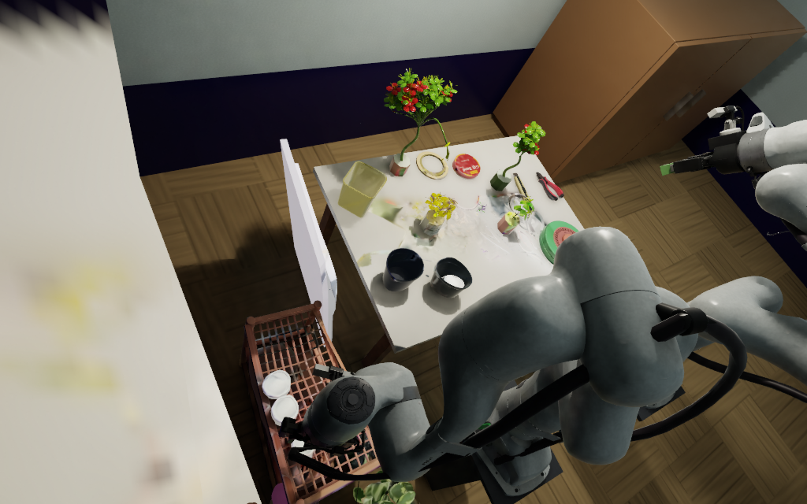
- Across, is the yellow square tub @ (x=362, y=176) bigger than 0.072 metres?
(1) Yes (2) No
- 1
- width of the dark pot @ (x=406, y=262)? A rough figure will do.
- 0.1 metres
- how far away is the white pot @ (x=270, y=383) from the camera in this shot
(1) 0.6 metres (2) 1.1 metres
- 2
- Quick check: how far is the artificial potted plant @ (x=503, y=181) from the yellow square tub @ (x=362, y=176)?
(1) 0.9 metres (2) 0.5 metres
- 2
